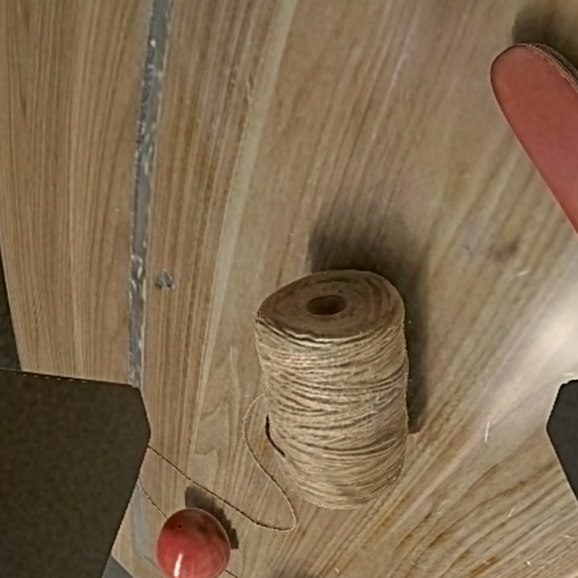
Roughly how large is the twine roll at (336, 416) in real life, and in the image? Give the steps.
Real size ~ 11.8 cm
Edge pixels: (325, 271), (343, 508)
Size in pixels = sqrt((343 - 325)**2 + (508 - 271)**2) = 238 px
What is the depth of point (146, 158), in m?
0.325
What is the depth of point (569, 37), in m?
0.163
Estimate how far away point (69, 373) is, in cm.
57.0
